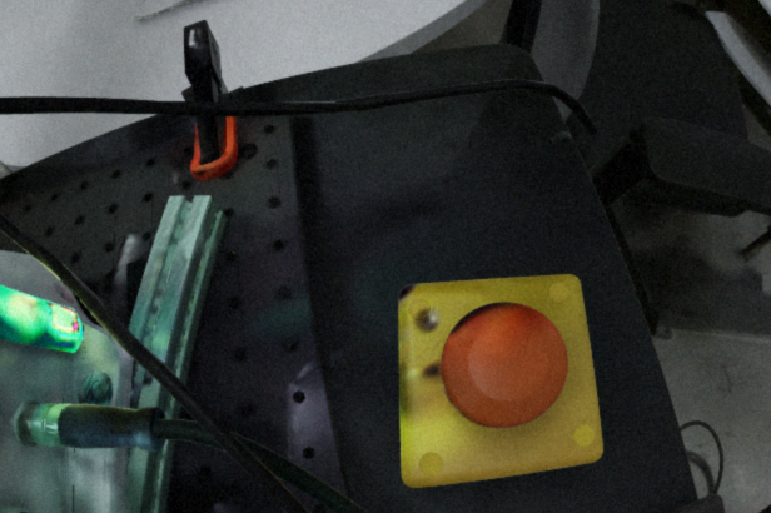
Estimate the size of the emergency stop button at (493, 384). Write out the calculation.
True size ≈ 7.2 cm
Edges: (482, 279), (504, 476)
Apparent size = √((504 − 482)² + (476 − 279)²) = 198 px
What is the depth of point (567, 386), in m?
0.174
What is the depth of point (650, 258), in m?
1.152
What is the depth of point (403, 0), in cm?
41.5
